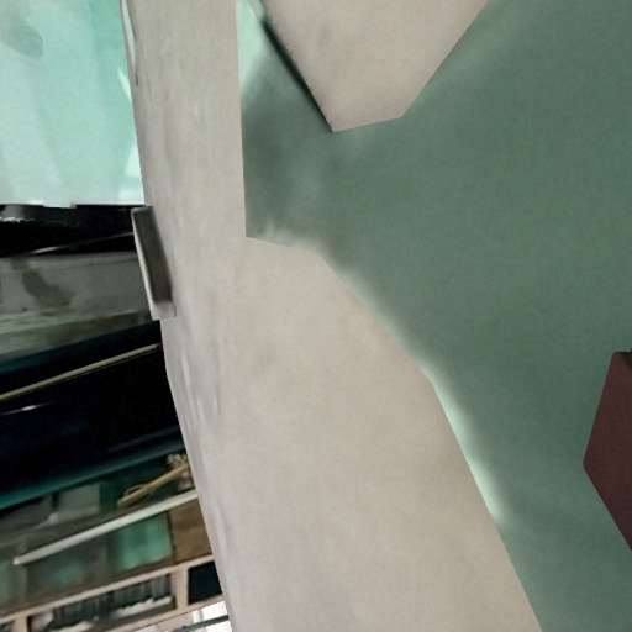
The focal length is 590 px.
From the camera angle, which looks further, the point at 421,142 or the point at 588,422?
the point at 421,142

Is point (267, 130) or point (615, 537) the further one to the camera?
point (267, 130)

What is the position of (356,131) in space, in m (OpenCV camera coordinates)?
(0.010, -0.047, 0.151)

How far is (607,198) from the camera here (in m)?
0.080

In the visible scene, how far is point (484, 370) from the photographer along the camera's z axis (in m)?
0.115

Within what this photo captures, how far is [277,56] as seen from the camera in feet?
0.653

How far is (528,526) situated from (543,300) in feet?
0.144

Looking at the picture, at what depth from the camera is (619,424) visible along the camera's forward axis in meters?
0.073

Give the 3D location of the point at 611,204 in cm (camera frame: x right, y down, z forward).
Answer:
(4.0, -1.5, 8.0)

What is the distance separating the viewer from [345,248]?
0.171 metres

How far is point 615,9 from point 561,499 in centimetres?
7.4

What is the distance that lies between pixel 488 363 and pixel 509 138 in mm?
42

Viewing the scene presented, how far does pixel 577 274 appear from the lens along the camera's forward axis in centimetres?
8.8

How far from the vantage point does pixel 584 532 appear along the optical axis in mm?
96

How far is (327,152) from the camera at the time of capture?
6.73 inches

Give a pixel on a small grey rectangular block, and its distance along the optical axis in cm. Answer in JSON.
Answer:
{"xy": [166, 306], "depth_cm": 72.8}

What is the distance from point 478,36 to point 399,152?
0.035m

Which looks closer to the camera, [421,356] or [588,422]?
[588,422]
